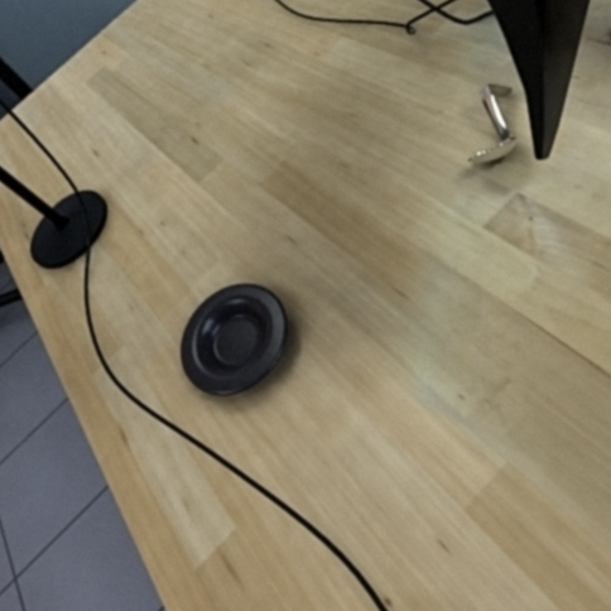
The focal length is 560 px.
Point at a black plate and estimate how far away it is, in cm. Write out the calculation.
Pixel: (236, 360)
Opposite edges: (190, 382), (276, 296)
Apparent size = sqrt((276 - 190)^2 + (382 - 296)^2) = 122 px
Actual size: about 10.8 cm
Depth = focal length * actual size / apparent size = 560 * 10.8 / 122 = 49.6 cm
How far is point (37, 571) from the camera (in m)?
1.335
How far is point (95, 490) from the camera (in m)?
1.390
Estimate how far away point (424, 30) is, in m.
0.659
